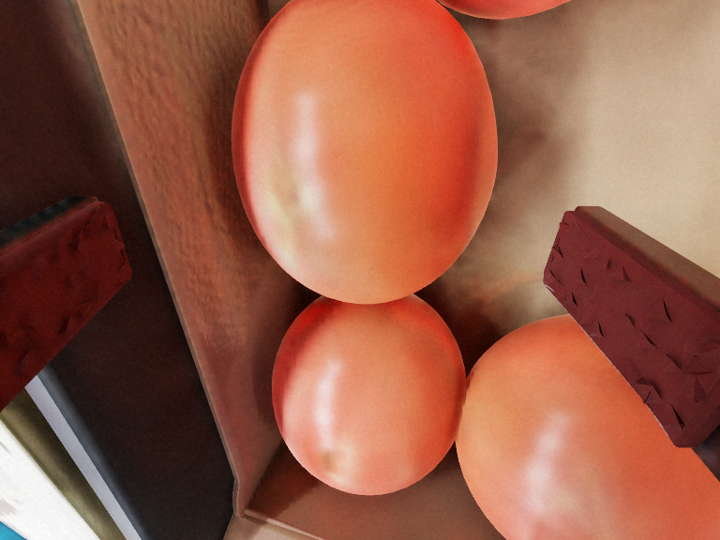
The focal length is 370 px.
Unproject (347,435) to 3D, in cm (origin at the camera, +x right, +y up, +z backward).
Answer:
(-0.4, -5.9, -13.2)

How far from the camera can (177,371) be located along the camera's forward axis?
0.426 ft

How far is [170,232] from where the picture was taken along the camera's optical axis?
0.375ft

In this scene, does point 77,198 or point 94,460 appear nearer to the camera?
point 77,198

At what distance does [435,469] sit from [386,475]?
0.200 ft

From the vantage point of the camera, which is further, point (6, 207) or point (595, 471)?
point (595, 471)

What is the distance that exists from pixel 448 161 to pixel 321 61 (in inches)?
1.46

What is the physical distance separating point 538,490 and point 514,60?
138 millimetres

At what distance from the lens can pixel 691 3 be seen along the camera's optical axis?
104 millimetres

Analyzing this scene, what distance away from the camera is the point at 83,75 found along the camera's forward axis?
88 mm

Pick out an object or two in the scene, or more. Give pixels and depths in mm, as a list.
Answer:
- tomato (371,416): 129 mm

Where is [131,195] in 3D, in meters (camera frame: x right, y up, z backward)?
(-0.064, 0.021, -0.104)

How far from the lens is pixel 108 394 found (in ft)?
0.351

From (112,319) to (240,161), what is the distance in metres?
0.057

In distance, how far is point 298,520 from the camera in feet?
0.556

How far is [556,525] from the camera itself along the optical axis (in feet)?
0.366

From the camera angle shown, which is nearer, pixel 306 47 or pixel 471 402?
pixel 306 47

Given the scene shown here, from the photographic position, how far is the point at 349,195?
0.295ft
